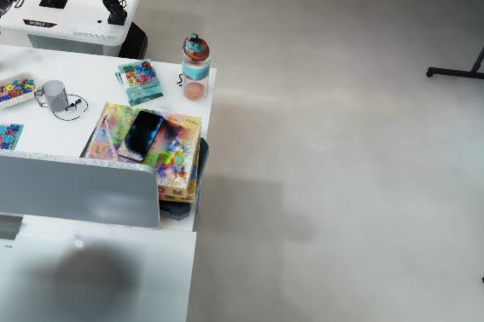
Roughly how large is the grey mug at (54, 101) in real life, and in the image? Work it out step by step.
Real size ≈ 11.5 cm
Edges: (45, 83), (59, 112)
Size in the image = √((59 - 45)² + (112 - 83)²) = 32 px
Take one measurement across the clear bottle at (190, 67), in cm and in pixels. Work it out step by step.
Real size ≈ 9.8 cm
Edges: (181, 67), (209, 67)
Size in the image = 209 - 181 = 28 px
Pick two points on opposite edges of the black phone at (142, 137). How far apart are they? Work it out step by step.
Real size ≈ 8.3 cm
Edges: (128, 130), (152, 142)
Size in the image = √((152 - 128)² + (142 - 130)²) = 27 px
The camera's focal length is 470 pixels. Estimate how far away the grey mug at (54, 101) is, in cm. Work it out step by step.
Distance = focal length × real size / size in the image = 470 × 11.5 / 32 = 168.9 cm
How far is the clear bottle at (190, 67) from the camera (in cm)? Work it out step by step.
Distance = focal length × real size / size in the image = 470 × 9.8 / 28 = 164.5 cm
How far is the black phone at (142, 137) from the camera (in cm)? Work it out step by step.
Distance = focal length × real size / size in the image = 470 × 8.3 / 27 = 144.5 cm
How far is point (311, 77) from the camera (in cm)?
291.6
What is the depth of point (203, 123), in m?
1.702
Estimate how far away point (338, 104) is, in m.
2.797
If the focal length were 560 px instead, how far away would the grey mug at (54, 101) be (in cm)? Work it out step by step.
Distance = focal length × real size / size in the image = 560 × 11.5 / 32 = 201.2 cm
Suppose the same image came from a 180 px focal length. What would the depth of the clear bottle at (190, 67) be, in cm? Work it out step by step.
Distance = focal length × real size / size in the image = 180 × 9.8 / 28 = 63.0 cm
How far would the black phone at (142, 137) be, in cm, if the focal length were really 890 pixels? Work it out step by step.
Distance = focal length × real size / size in the image = 890 × 8.3 / 27 = 273.6 cm
